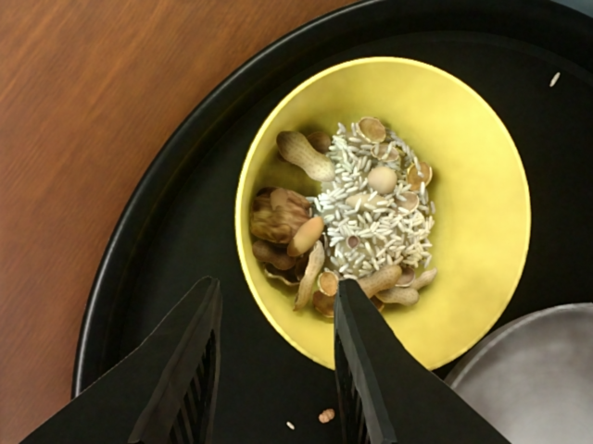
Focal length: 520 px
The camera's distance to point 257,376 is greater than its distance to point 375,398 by 14.9 cm.
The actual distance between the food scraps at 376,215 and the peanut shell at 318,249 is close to 3.3 cm.
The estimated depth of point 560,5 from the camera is 24.6 cm.
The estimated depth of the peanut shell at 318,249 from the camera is 20.8 cm.
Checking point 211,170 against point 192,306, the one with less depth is point 192,306.
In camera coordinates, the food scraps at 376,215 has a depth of 22.4 cm.
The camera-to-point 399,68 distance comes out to 19.7 cm.
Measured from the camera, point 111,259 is 19.2 cm away.
